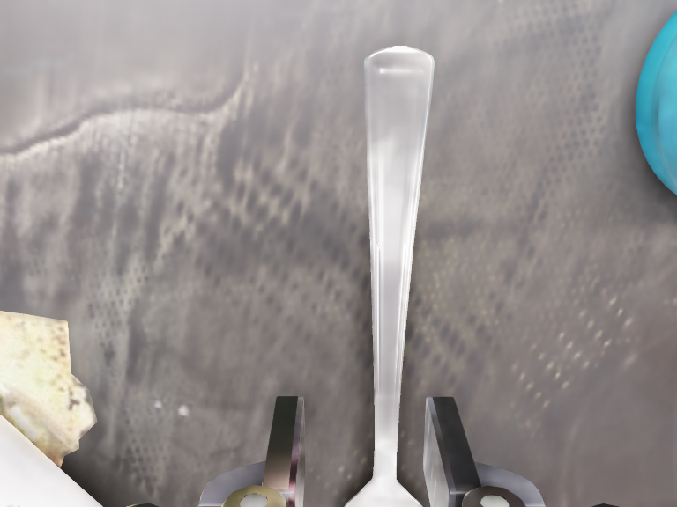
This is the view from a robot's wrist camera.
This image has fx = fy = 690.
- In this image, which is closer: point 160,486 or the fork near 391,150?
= fork near 391,150
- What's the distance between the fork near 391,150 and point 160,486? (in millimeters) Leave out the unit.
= 124
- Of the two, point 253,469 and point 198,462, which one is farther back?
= point 198,462
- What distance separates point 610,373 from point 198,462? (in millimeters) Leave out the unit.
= 124
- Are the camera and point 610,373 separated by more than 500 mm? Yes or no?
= no
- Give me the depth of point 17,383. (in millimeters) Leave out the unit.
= 201
